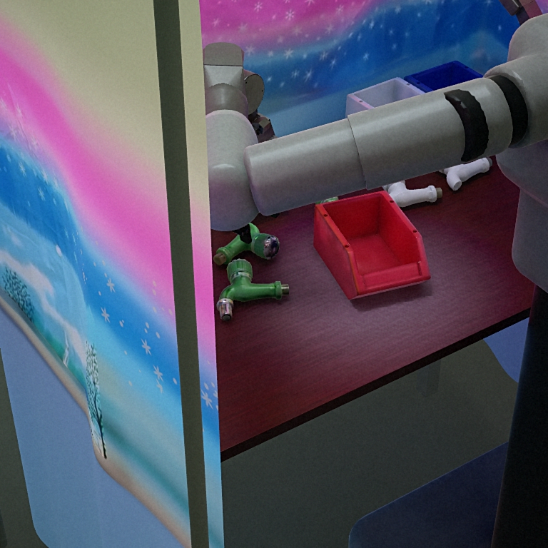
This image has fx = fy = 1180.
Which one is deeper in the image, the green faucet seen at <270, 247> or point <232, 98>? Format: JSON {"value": "green faucet seen at <270, 247>"}
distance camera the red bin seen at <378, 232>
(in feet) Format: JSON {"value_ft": 6.3}
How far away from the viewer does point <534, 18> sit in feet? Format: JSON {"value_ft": 4.6}
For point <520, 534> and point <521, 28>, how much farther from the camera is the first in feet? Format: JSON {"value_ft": 1.6}
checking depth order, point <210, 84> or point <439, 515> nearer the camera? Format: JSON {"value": "point <210, 84>"}
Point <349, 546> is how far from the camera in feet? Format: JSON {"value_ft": 6.7}
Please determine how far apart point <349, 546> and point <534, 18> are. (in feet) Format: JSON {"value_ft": 3.3}
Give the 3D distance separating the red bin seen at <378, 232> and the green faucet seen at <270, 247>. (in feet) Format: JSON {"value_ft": 0.6}
